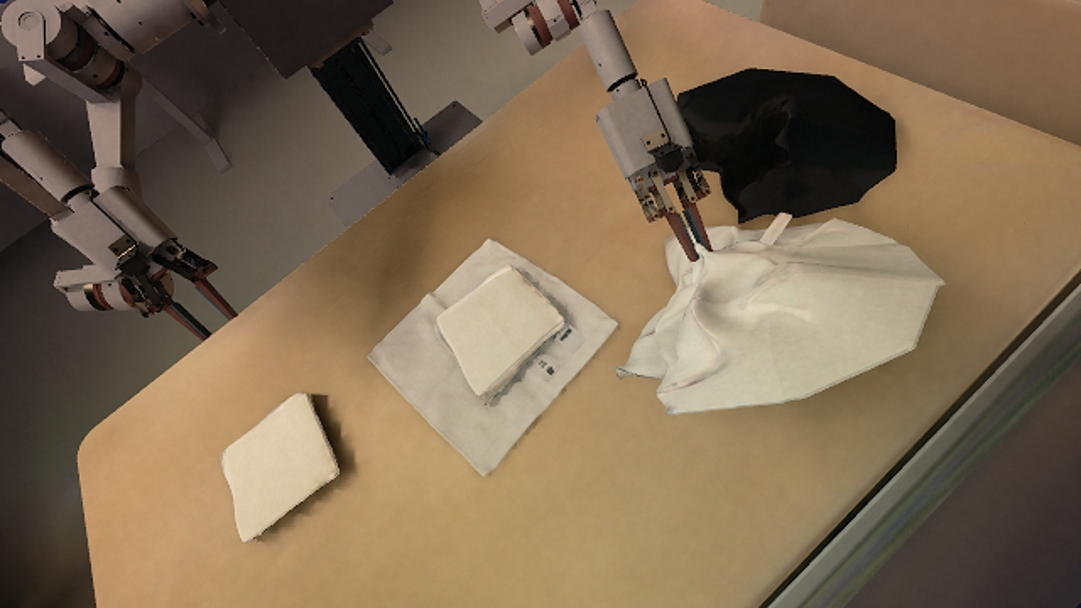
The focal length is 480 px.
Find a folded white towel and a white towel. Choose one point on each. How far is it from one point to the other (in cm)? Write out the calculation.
Folded white towel: pixel (286, 472), depth ≈ 71.5 cm
White towel: pixel (436, 397), depth ≈ 74.2 cm
Difference across the image ≈ 24.1 cm
Depth difference = 74.2 − 71.5 = 2.7 cm
Straight-line distance = √(difference across the image² + depth difference²) = √(24.1² + 2.7²) = 24.3 cm
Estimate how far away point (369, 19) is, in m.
0.965
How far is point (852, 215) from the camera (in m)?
0.710
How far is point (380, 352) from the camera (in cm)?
81.1
